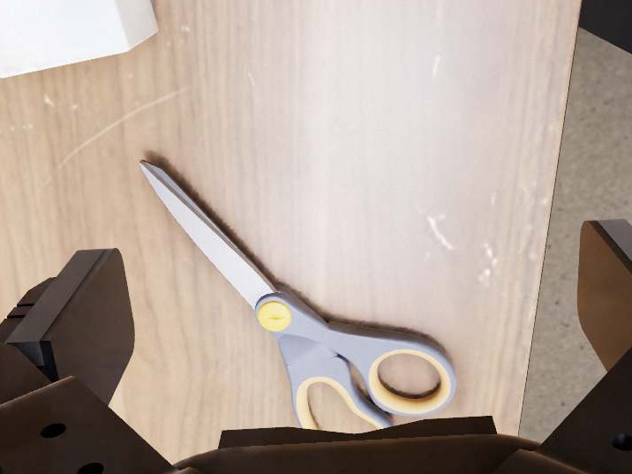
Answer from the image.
From the viewpoint of this photo, the scissors located at [327, 354] are 40 centimetres away.
The Euclidean distance from the surface at [179, 440] to the scissors located at [327, 354] measures 10 centimetres.
The surface at [533, 199] lies at roughly 38 centimetres from the camera.
From the look of it, the surface at [67, 379] is 9 centimetres from the camera.
Between the surface at [409, 181] and the surface at [179, 440], the one that comes first in depth is the surface at [409, 181].
As the crow flies, the surface at [409, 181] to the surface at [244, 228] is 8 centimetres.
From the look of it, the surface at [460, 20] is 35 centimetres from the camera.
